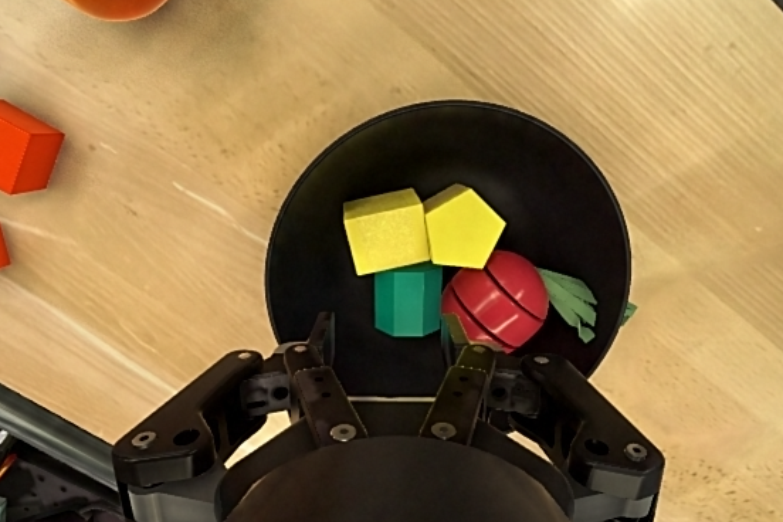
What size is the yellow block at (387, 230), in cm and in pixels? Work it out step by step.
True size ≈ 3.9 cm
Edges: (348, 239), (425, 223)
Size in pixels = √((425 − 348)² + (239 − 223)²) = 79 px
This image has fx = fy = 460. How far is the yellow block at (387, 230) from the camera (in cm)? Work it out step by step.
Distance from the camera = focal length × true size / size in pixels = 460 × 3.9 / 79 = 22.7 cm
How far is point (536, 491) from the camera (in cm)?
7.8
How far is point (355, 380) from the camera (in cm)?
25.7
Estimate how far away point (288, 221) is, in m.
0.214
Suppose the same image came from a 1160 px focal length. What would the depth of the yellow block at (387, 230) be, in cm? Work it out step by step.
Distance from the camera = focal length × true size / size in pixels = 1160 × 3.9 / 79 = 57.3 cm
